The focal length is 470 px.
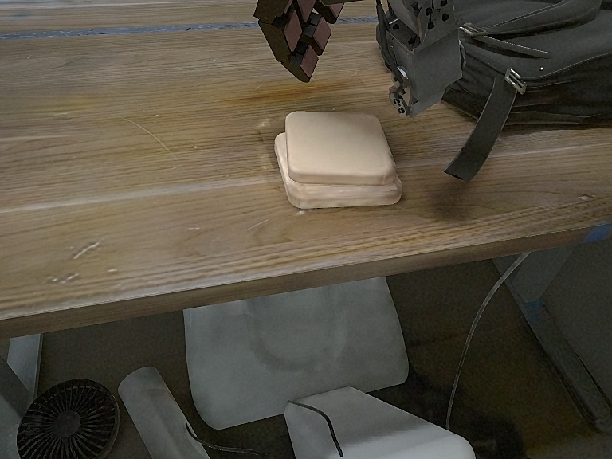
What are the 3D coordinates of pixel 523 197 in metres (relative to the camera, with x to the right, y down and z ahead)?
(0.207, -0.031, 0.445)

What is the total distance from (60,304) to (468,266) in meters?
1.414

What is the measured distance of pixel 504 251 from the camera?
1.367 ft

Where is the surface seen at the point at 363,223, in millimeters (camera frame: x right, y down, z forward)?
(50, -5, 406)

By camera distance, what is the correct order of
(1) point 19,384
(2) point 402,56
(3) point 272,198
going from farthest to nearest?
1. (1) point 19,384
2. (3) point 272,198
3. (2) point 402,56

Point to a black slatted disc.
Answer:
(66, 430)

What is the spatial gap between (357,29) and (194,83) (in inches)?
11.08

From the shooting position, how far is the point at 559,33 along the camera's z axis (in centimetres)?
56.3

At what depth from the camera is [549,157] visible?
1.623ft

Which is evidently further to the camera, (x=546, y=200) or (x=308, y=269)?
(x=546, y=200)

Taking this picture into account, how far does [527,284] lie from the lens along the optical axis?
139.0 centimetres

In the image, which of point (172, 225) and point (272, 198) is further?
point (272, 198)

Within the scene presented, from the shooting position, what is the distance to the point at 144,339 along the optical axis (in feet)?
4.214

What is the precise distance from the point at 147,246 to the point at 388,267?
19.5 centimetres

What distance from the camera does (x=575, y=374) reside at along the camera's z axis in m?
1.256

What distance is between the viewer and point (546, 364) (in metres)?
1.308

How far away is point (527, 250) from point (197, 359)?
0.920 m

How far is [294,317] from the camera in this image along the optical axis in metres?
1.243
